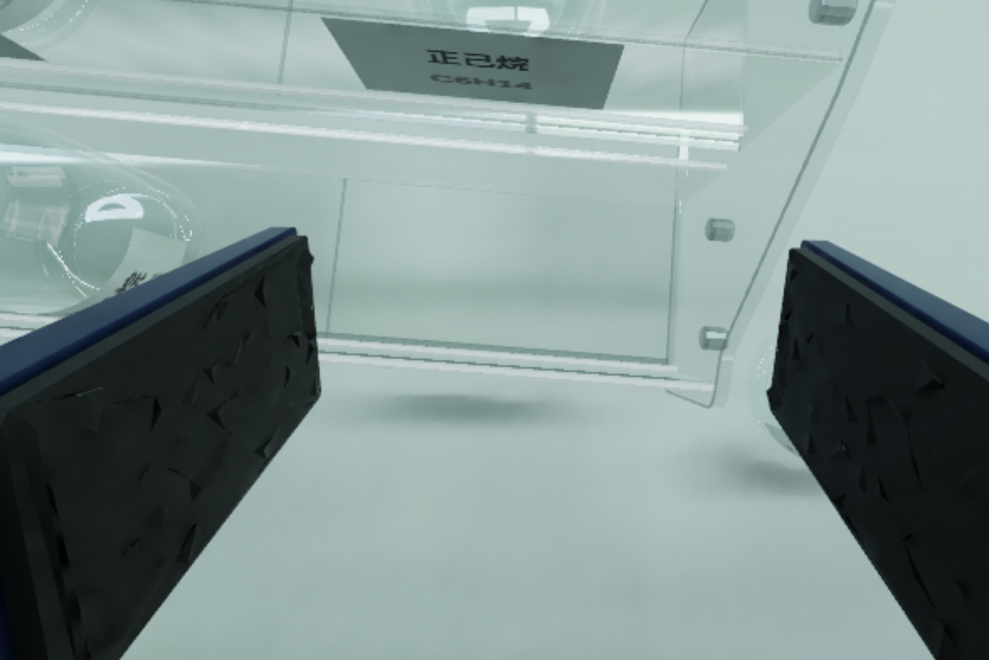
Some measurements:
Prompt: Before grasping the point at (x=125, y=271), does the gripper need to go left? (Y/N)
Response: Y.

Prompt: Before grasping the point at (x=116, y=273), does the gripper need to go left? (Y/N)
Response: Y.

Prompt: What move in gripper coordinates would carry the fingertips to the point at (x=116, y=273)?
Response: 10.7 cm to the left; 1.1 cm down; 6.0 cm forward.

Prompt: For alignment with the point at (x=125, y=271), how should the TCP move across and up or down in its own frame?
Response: 10.7 cm to the left; 1.1 cm down.

